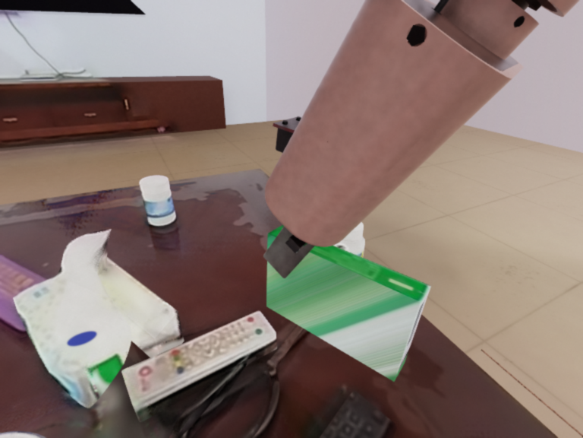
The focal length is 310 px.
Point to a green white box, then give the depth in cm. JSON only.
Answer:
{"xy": [319, 296], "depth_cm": 24.6}

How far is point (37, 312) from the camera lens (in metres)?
0.293

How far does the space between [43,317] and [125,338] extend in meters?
0.105

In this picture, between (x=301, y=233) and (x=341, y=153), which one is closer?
(x=341, y=153)

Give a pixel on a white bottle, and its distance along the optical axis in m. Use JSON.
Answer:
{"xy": [153, 198], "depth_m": 0.499}

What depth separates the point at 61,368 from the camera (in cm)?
25.6

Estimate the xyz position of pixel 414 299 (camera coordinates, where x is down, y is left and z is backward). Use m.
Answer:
(0.050, -0.078, -0.197)

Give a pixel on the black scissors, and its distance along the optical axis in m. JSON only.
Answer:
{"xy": [192, 407], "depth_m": 0.255}

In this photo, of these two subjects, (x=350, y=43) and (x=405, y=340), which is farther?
(x=405, y=340)

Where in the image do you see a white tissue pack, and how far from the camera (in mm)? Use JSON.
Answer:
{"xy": [96, 329], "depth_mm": 262}

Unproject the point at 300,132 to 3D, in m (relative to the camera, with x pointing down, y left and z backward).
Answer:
(-0.035, -0.004, -0.126)

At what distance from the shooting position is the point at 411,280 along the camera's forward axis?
21.3cm

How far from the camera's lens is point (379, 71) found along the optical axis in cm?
9.5

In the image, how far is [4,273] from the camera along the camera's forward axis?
1.223ft

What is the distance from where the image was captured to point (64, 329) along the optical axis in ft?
0.884

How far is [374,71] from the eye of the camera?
9.6 cm

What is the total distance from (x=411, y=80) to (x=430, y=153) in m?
0.030

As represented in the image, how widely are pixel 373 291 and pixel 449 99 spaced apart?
148mm

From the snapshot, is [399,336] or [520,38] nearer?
[520,38]

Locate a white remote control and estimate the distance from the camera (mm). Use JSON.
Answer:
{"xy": [173, 372], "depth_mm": 268}

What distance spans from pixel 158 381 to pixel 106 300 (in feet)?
0.300

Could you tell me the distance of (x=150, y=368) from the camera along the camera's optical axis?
0.896 ft
